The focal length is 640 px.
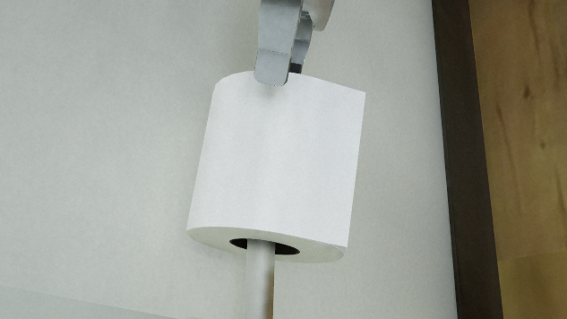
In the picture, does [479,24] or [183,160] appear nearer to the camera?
[183,160]

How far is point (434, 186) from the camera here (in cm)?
77.0

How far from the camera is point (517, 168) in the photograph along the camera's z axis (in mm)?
859

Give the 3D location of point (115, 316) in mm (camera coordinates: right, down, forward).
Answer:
(-103, 96, 393)

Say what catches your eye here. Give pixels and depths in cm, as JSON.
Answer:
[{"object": "toilet roll", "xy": [304, 174], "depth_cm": 38.5}]

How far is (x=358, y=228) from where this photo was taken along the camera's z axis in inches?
24.44

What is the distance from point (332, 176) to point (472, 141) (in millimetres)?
536

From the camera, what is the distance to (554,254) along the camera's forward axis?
787 millimetres

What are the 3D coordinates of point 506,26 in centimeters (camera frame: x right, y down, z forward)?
(33.2, -19.8, 94.5)

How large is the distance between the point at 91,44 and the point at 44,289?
0.167 metres

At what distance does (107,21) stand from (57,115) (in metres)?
0.086

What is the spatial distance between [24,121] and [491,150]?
680 millimetres

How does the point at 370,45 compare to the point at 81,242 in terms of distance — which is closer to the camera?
the point at 81,242

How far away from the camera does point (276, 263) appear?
0.516 metres

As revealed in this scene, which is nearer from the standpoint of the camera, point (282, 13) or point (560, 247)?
point (282, 13)

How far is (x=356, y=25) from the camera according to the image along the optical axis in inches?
28.48

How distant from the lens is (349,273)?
0.590m

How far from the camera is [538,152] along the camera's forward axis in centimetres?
84.6
